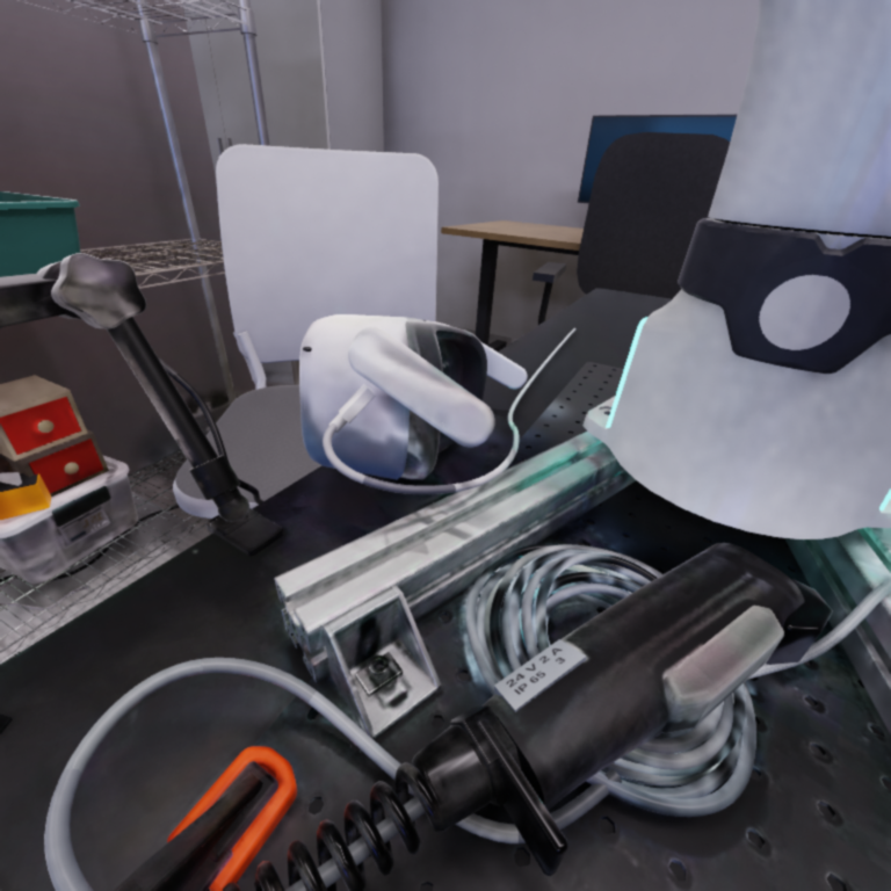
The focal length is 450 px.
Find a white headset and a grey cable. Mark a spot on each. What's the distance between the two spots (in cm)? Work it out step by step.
White headset: pixel (376, 398), depth ≈ 26.3 cm
Grey cable: pixel (62, 878), depth ≈ 11.5 cm
Offset in the image plane ≈ 15.1 cm
Depth offset = 26.3 - 11.5 = 14.8 cm
Total distance = √(offset in the image plane² + depth offset²) = √(15.1² + 14.8²) = 21.1 cm
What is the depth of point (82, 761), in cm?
13.9
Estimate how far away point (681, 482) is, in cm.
24.8
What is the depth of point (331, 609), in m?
0.204
